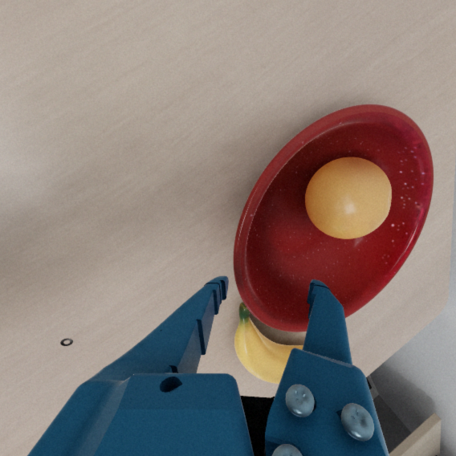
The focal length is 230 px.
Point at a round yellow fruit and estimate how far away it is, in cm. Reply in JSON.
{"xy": [335, 209], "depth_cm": 14.8}
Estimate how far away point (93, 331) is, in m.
0.168
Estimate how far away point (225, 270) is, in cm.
19.4
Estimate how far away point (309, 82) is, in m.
0.157
